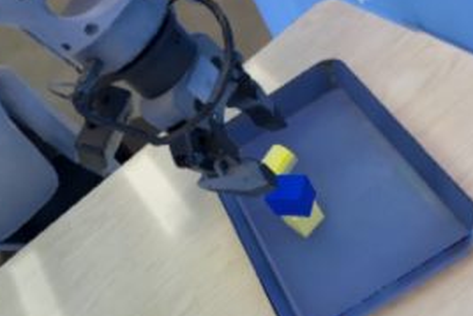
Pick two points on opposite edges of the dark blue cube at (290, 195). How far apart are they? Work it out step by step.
Real span ~ 3.7 cm
Edge pixels: (290, 175), (290, 214)
Span in the image = 214 - 175 = 39 px
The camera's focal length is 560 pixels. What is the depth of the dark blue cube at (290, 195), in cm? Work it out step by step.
Depth = focal length * real span / span in the image = 560 * 3.7 / 39 = 53.1 cm
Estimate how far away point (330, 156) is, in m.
0.590
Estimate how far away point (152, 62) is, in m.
0.369
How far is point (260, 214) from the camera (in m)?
0.583
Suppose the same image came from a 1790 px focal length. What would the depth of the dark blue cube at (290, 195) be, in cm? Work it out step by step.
Depth = focal length * real span / span in the image = 1790 * 3.7 / 39 = 169.8 cm
